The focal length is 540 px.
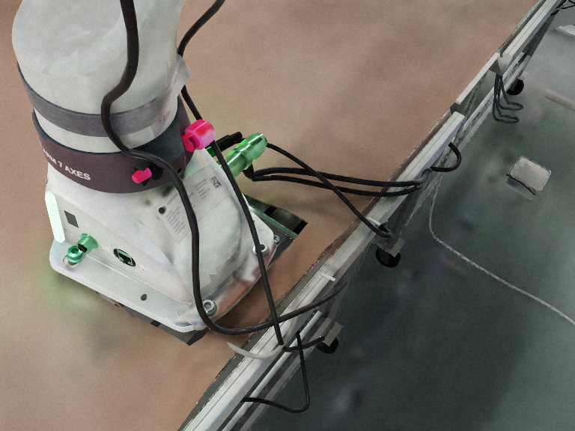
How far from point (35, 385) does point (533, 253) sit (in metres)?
1.470

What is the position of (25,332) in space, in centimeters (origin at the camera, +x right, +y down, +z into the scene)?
(-23.8, 10.6, 48.6)

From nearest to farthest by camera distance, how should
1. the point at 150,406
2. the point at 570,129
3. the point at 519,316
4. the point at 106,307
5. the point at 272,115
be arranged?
the point at 150,406, the point at 106,307, the point at 272,115, the point at 519,316, the point at 570,129

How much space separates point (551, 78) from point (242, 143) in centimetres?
200.7

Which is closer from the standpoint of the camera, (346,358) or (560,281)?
(346,358)

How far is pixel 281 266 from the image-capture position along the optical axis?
0.538m

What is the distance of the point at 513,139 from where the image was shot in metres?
1.885

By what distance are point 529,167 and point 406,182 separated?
1282 mm

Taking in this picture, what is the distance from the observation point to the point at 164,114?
1.339 ft

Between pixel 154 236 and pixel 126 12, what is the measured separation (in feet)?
0.705

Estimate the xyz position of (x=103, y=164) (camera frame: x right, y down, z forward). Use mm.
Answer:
(-140, -39, 408)

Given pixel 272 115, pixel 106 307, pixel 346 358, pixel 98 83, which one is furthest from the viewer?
pixel 346 358

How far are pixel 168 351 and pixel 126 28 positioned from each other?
293 millimetres

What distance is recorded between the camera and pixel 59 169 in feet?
1.404

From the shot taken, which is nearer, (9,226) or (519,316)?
(9,226)

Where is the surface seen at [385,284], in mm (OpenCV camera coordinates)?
(265, 188, 1451)

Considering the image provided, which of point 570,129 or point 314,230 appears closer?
point 314,230

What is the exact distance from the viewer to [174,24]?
14.40 inches

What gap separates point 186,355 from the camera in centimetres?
46.8

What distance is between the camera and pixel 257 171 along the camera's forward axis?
1.899ft

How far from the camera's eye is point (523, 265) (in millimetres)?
1553

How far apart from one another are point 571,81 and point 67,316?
2222mm

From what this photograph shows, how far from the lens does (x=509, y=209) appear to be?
5.506 ft
